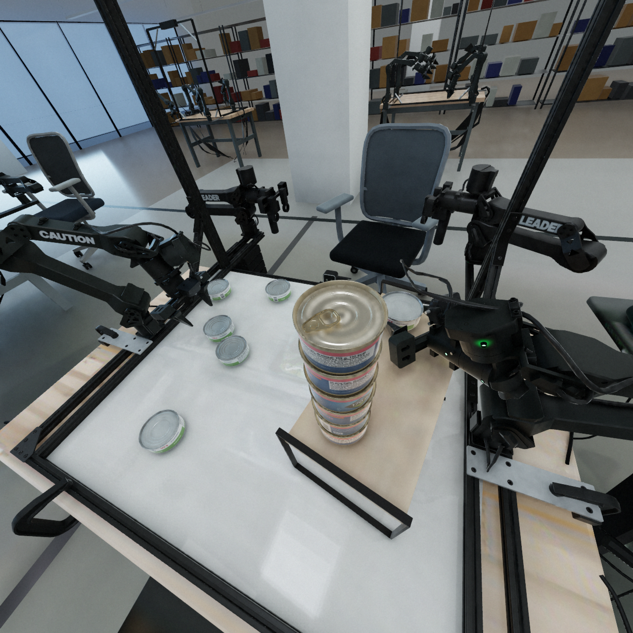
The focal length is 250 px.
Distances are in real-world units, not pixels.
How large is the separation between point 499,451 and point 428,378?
0.504ft

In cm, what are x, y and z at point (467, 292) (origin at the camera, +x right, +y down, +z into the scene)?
(45.5, -7.2, 75.6)

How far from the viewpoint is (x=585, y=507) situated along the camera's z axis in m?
0.397

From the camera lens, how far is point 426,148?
1.401 metres

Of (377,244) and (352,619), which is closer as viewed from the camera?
(352,619)

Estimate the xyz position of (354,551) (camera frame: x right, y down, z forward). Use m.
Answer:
(0.062, 0.382, 0.409)

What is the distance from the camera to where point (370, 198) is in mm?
1697

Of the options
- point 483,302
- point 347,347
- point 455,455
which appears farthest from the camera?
point 455,455

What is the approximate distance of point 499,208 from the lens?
700 millimetres

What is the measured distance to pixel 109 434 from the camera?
58.9 cm

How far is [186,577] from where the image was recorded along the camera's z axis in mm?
395

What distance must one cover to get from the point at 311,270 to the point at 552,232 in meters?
1.777

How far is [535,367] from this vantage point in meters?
0.282

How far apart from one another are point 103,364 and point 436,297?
90.4 centimetres

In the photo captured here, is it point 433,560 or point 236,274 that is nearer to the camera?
point 433,560

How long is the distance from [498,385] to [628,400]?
1.560 feet

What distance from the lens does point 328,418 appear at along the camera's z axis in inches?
12.64
